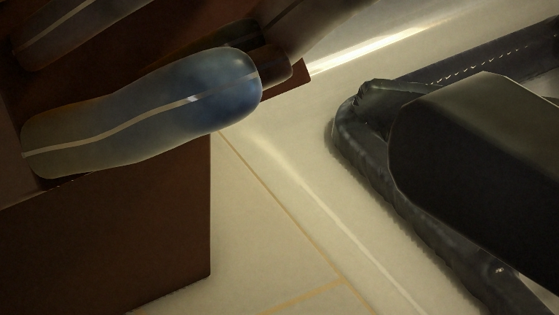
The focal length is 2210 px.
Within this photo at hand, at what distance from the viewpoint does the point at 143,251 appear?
0.84m

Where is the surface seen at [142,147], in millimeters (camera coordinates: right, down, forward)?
(-37, -3, 602)

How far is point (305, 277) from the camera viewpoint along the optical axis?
877 mm

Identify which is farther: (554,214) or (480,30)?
(480,30)

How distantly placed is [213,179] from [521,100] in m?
0.37

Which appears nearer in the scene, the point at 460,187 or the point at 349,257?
the point at 460,187

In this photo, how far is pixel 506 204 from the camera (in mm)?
539

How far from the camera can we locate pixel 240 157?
0.93 m

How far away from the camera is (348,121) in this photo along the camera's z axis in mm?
952

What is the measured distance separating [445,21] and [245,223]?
0.565 ft

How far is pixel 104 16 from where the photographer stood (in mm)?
619

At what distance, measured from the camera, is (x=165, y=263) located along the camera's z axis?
856mm

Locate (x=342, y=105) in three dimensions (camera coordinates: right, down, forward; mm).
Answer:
(27, -23, 961)

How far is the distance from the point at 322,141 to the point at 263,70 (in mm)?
333

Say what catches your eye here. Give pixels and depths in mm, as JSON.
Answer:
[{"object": "knife", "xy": [48, 141], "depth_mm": 665}]

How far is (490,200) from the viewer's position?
542 millimetres

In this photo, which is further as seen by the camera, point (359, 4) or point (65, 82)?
point (65, 82)

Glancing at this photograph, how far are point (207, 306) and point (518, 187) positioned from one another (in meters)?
0.35
